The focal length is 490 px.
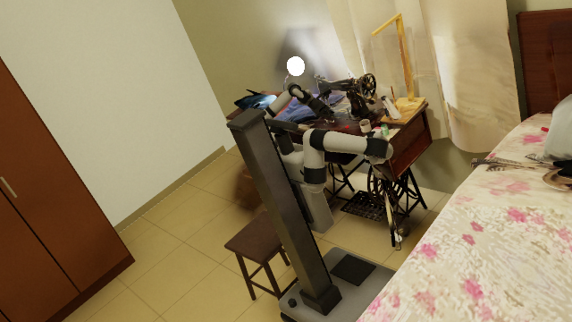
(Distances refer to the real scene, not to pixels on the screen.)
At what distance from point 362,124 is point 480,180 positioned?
0.687 m

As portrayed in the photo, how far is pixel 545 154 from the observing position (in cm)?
188.8

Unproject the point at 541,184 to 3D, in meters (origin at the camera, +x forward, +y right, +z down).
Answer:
(1.797, 0.932, 0.087)

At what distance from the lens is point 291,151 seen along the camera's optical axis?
2.043 metres

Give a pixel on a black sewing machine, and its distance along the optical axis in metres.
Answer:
(361, 93), 2.492 metres

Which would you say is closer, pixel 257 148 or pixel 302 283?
pixel 257 148

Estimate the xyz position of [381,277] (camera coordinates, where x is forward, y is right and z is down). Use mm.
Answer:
(2376, 460, 563)

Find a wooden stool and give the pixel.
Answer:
(264, 233)

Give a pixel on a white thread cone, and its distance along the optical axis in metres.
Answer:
(397, 116), 2.434 metres

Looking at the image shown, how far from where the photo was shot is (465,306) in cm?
147.4

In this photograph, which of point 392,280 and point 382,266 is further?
point 382,266

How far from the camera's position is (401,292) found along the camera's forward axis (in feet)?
5.244

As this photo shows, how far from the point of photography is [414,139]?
2.513 m

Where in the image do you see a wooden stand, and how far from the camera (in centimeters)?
[408, 103], 254.6 centimeters

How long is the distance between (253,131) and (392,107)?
0.859 m

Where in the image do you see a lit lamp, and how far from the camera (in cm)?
(298,64), 308.1 cm

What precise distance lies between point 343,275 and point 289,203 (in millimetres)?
633

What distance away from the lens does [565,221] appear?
1.615 m

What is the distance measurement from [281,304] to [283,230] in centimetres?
55.9

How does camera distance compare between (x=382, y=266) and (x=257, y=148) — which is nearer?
(x=257, y=148)

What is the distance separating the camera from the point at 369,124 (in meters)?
2.453

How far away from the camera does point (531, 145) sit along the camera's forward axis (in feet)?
6.585
